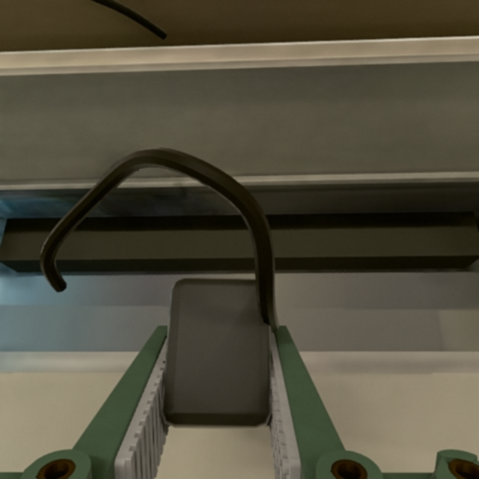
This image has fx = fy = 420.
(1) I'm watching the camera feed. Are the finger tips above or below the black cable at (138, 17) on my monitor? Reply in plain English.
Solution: In the photo, the finger tips are below the black cable at (138, 17).
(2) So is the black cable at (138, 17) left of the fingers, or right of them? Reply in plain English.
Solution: Looks like left.
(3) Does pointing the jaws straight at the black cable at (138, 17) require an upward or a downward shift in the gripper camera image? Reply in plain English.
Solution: Move the hand up.
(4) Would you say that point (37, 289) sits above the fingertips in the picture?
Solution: Yes.
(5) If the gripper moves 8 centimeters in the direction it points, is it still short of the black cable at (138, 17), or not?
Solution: Yes.
